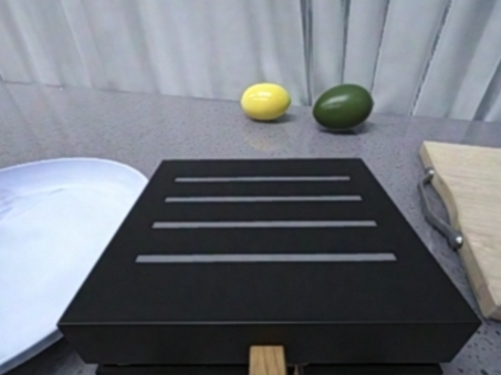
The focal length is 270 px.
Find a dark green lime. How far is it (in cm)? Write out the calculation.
Location: (340, 102)
Edges: (326, 90), (360, 124)
Apparent size = √((360 - 326)² + (124 - 90)²) = 48 px
Actual size ≈ 6.8 cm
Distance from the camera = focal length × actual size / apparent size = 270 × 6.8 / 48 = 38.2 cm
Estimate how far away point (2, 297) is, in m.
0.182
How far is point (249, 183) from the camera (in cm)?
17.9
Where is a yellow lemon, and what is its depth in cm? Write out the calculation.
Location: (271, 95)
Edges: (241, 101), (290, 101)
Apparent size = 290 - 241 = 49 px
Actual size ≈ 7.8 cm
Distance from the camera = focal length × actual size / apparent size = 270 × 7.8 / 49 = 43.0 cm
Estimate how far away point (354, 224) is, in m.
0.143
